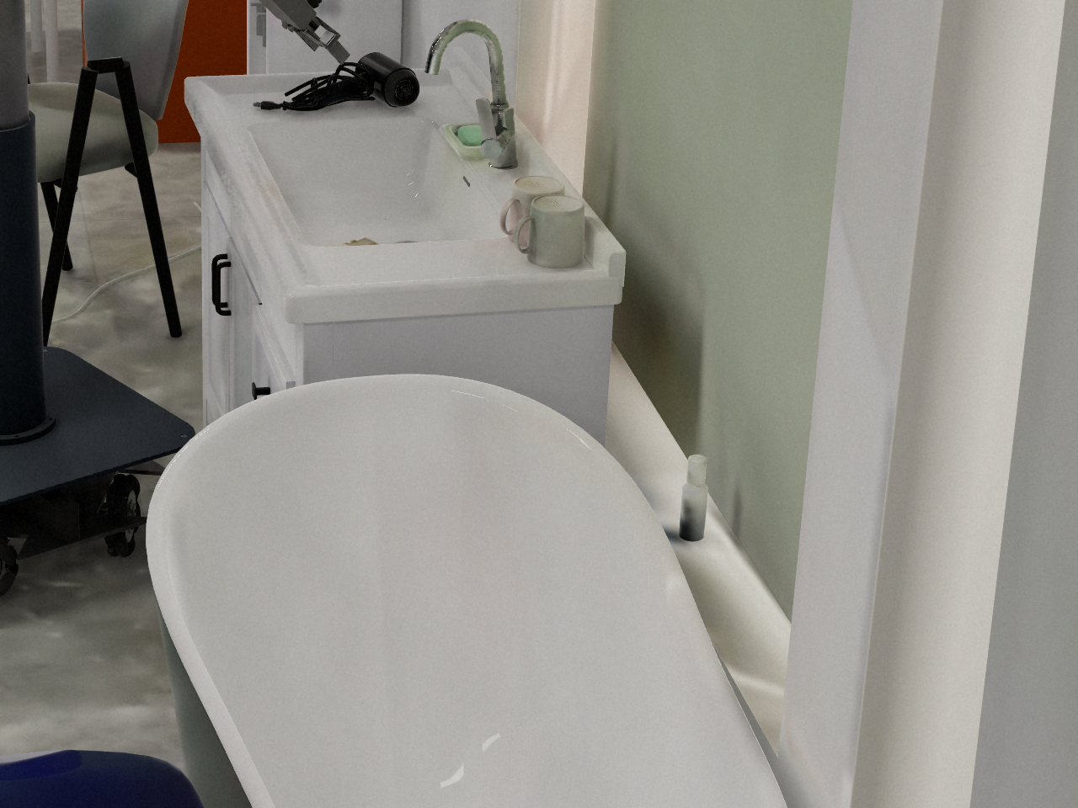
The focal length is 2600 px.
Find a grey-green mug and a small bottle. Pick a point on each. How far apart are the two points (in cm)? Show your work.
Grey-green mug: at (552, 239), depth: about 388.3 cm
Small bottle: at (686, 530), depth: about 376.7 cm
Gap in the image plane: about 47.2 cm
Depth gap = 388.3 - 376.7 = 11.6 cm
Straight-line distance = sqrt(gap in the image plane^2 + depth gap^2) = sqrt(47.2^2 + 11.6^2) = 48.6 cm
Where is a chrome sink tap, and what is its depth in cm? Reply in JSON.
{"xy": [493, 148], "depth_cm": 419.4}
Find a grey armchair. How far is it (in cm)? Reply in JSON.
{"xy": [136, 69], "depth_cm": 554.1}
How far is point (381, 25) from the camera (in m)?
5.449
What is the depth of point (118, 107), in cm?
547.0
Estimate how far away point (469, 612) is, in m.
3.728
